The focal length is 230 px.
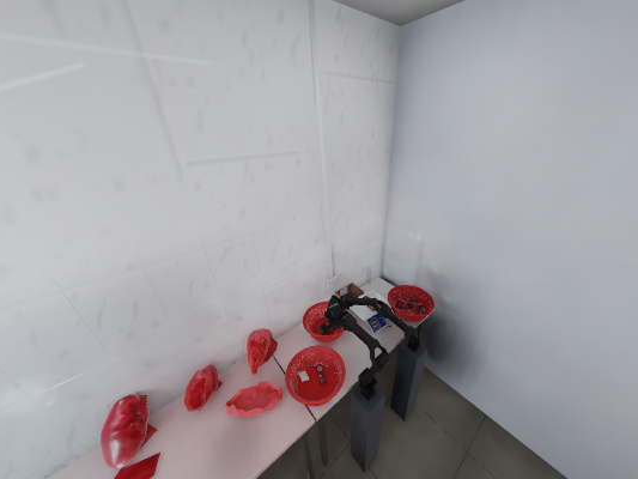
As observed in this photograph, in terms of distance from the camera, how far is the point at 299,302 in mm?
1751

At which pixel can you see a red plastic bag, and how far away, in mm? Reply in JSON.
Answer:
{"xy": [125, 434], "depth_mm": 1131}

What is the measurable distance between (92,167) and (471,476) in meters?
2.68

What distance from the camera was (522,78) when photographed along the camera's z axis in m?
0.99

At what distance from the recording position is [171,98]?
958 mm

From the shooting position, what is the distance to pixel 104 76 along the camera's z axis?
2.783ft

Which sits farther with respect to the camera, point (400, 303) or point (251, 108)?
point (400, 303)

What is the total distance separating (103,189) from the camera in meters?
0.94

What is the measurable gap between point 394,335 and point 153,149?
173.1 cm

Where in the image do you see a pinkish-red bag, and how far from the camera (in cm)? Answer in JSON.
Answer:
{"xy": [237, 406], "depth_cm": 131.8}

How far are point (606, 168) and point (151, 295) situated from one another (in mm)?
2122

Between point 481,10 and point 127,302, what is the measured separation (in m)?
2.19

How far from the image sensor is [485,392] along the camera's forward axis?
166.5cm

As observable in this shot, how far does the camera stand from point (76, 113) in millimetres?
844

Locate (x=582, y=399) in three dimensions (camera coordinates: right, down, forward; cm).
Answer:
(154.4, 93.2, 115.4)

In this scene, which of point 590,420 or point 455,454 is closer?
point 590,420

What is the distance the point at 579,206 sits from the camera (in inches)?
37.40

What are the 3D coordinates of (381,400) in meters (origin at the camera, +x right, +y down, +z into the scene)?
(0.373, 0.917, 1.257)

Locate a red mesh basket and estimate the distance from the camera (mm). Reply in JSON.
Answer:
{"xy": [336, 373], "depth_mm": 1400}

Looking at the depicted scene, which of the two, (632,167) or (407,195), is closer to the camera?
(632,167)
